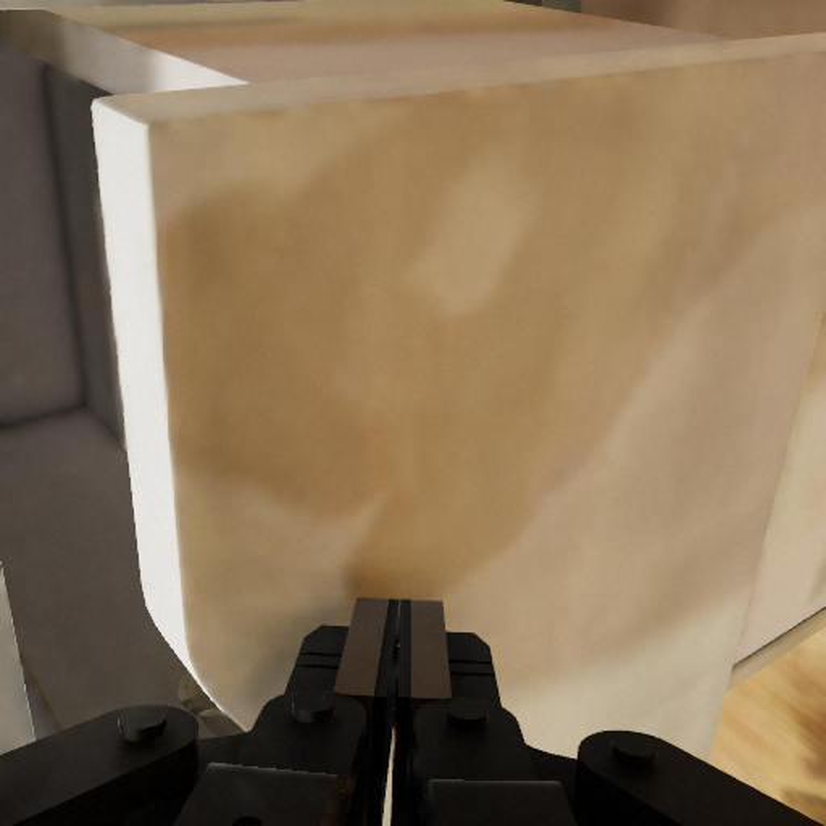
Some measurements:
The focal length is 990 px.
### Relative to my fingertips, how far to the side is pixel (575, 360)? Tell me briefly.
Looks like 0.030 m to the right.

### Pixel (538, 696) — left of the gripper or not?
No

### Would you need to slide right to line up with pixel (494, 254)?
Yes

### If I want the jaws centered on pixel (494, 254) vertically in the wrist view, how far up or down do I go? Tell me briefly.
It's 0.064 m up.

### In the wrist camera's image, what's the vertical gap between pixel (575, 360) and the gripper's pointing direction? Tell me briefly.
0.045 m up.

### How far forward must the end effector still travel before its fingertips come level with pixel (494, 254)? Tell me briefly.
Approximately 0.007 m.

